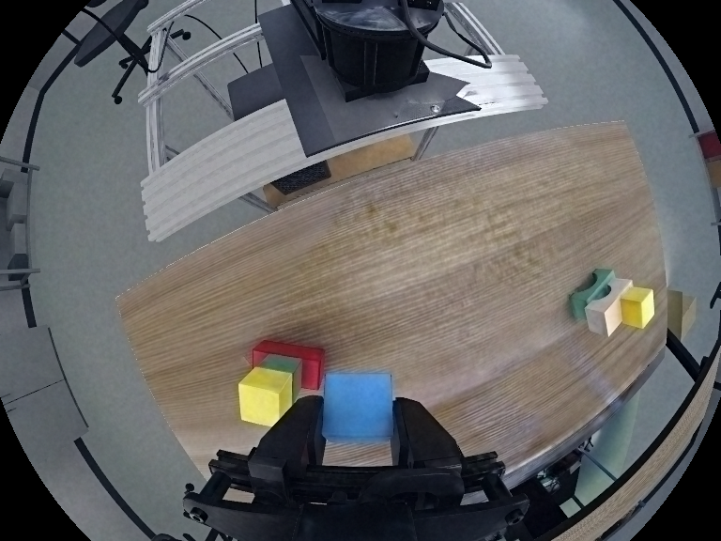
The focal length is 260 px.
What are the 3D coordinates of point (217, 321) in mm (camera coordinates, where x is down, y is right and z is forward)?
(51, -144, 234)

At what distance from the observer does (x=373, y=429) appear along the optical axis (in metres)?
0.094

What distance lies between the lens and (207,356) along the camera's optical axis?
0.236 m

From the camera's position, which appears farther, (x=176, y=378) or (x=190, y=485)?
(x=190, y=485)

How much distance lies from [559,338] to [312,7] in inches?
16.72

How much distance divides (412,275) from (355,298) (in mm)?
55

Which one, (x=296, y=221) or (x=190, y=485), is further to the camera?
(x=190, y=485)

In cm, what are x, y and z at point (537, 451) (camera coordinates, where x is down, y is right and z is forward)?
(24.5, 24.0, 23.9)

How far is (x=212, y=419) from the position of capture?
23.9 centimetres

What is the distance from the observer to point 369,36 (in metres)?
0.128

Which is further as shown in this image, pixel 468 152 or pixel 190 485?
pixel 190 485

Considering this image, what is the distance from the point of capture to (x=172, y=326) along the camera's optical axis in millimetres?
235

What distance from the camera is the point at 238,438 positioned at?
0.239m

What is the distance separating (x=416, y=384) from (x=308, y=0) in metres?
0.387

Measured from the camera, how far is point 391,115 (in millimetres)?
215

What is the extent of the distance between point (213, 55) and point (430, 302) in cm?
40.8

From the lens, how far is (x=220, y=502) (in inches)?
1.76

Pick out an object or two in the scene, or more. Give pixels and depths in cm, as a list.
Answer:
- blue block (358, 416): 9.8 cm
- green cube (293, 365): 18.6 cm
- yellow cube (263, 384): 14.9 cm
- red rectangular block (316, 372): 20.5 cm
- green arch block (599, 286): 20.1 cm
- beige arch block (607, 317): 17.2 cm
